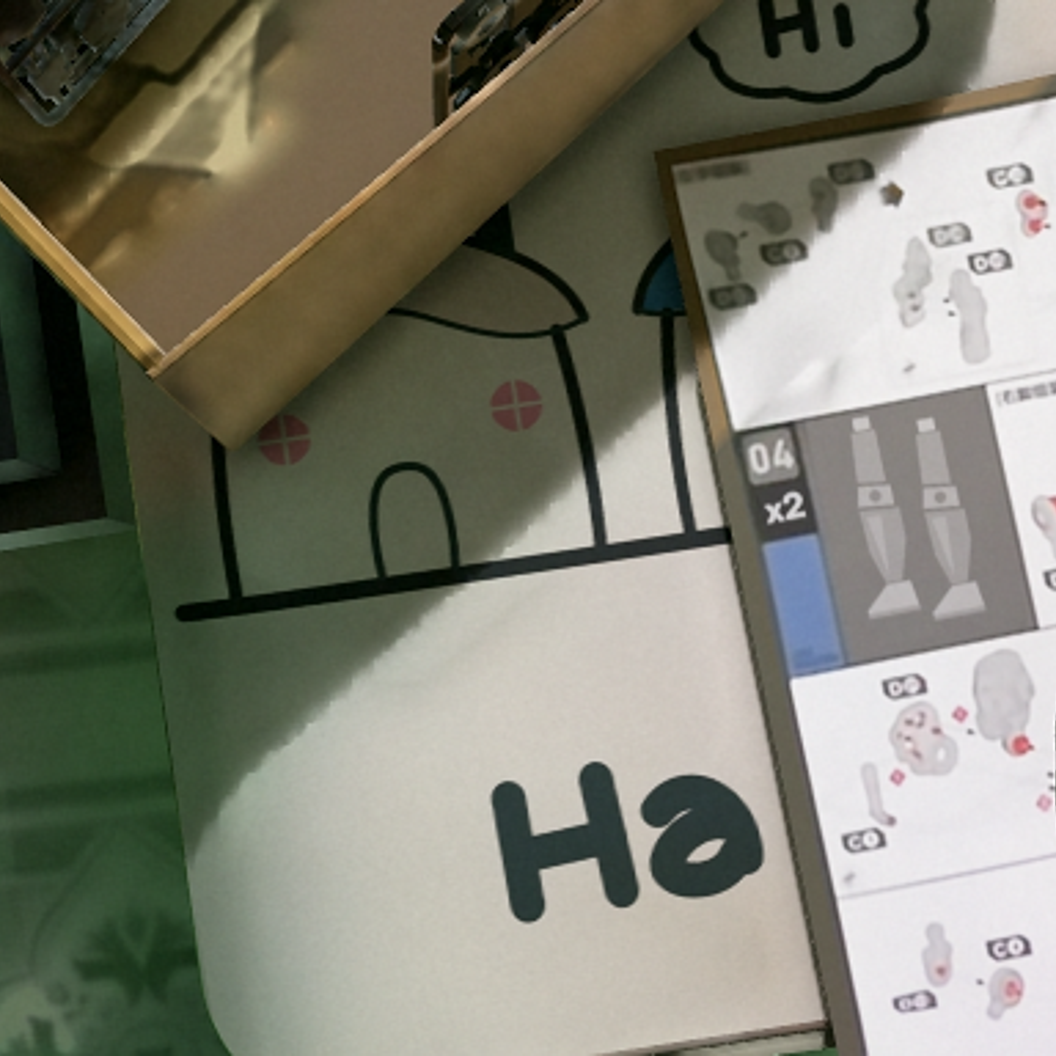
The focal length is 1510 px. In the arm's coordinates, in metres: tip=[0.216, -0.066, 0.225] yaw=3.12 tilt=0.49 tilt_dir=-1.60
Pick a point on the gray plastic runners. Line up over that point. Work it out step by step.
Gray plastic runners: pixel (108, 20)
Spot straight below the gripper: (432, 610)
Error right in the image ≈ -0.079 m
Error up in the image ≈ 0.143 m
Image right, in the arm's axes = (cos(yaw), sin(yaw)) = (cos(3.12), sin(3.12)) = (-1.000, 0.022)
Image up, in the arm's axes = (-sin(yaw), cos(yaw)) = (-0.022, -1.000)
Move = error right × image right + error up × image up = -0.079 × (-1.000, 0.022) + 0.143 × (-0.022, -1.000) = (0.076, -0.145) m
Goal = tip + move = (0.216, -0.066) + (0.076, -0.145) = (0.292, -0.211) m
Distance to move = √(0.076² + (-0.145)²) = 0.164 m
Already lined up (within 0.02 m)? 0.164 ≥ 0.02, so no
